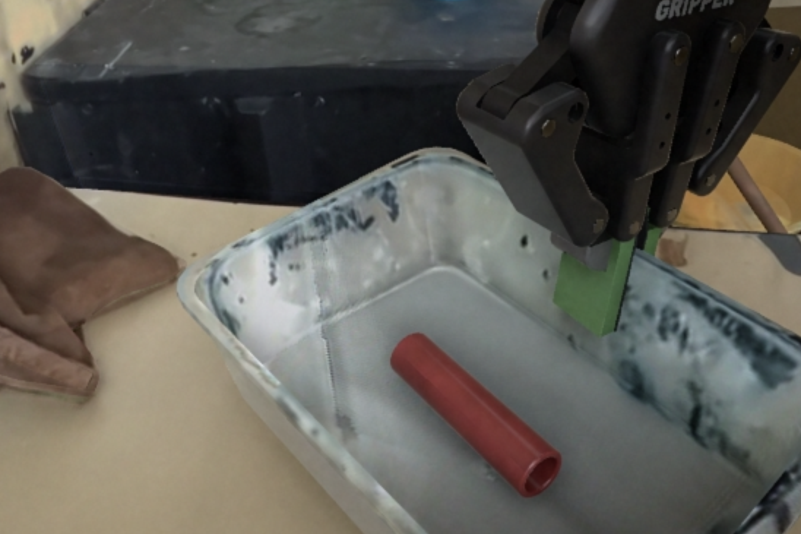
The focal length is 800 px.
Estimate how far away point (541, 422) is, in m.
0.27
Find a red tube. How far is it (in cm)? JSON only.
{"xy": [493, 441], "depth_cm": 24.6}
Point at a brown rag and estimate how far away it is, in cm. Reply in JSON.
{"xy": [47, 255], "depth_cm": 39.6}
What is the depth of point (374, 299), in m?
0.33
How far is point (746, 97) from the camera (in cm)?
26.0
